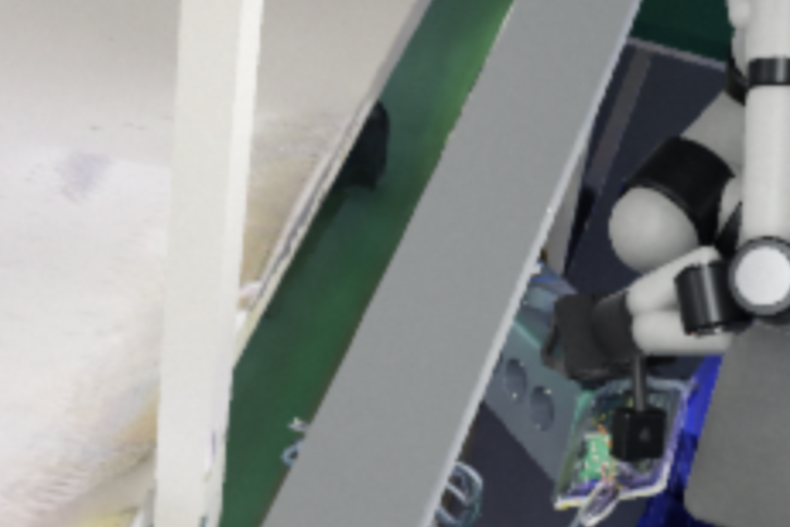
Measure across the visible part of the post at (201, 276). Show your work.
Actual size ≈ 5.1 cm
Edge pixels: (167, 275), (239, 279)
Size in pixels = √((239 − 167)² + (279 − 275)²) = 72 px
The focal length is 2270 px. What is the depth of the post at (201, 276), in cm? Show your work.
Depth = focal length × actual size ÷ size in pixels = 2270 × 5.1 ÷ 72 = 160.8 cm
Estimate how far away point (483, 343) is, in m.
1.040
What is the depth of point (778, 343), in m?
2.023
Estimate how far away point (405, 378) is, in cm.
101.5
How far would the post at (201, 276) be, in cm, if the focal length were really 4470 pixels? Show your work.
Depth = focal length × actual size ÷ size in pixels = 4470 × 5.1 ÷ 72 = 316.6 cm
